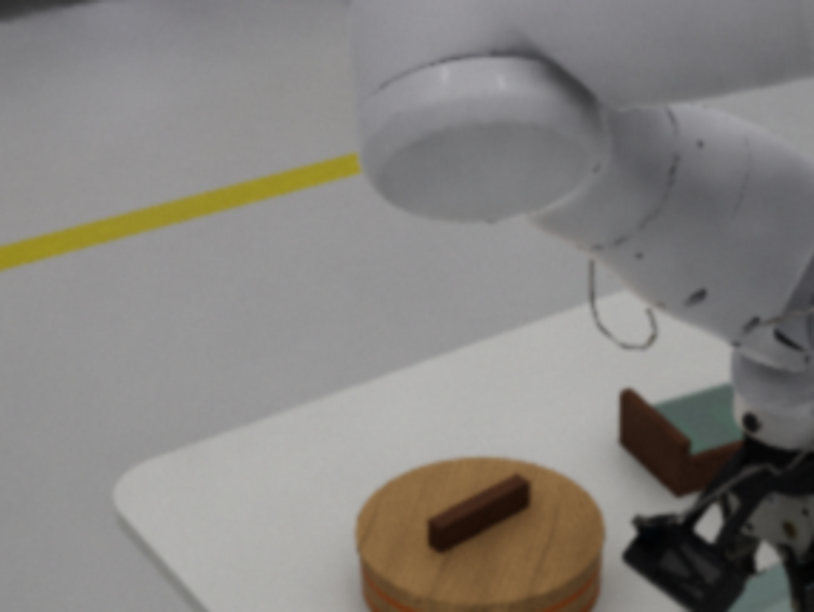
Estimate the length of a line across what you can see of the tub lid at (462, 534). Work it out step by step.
Actual size ≈ 17.6 cm
Edge pixels: (354, 534), (604, 534)
Apparent size = 604 − 354 = 250 px
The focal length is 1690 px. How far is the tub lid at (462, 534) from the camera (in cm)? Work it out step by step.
Distance = focal length × actual size ÷ apparent size = 1690 × 17.6 ÷ 250 = 119.0 cm
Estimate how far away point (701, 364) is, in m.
1.475
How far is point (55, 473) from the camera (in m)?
2.538
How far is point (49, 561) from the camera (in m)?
2.355
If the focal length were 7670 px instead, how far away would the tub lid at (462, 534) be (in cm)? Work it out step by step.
Distance = focal length × actual size ÷ apparent size = 7670 × 17.6 ÷ 250 = 540.0 cm
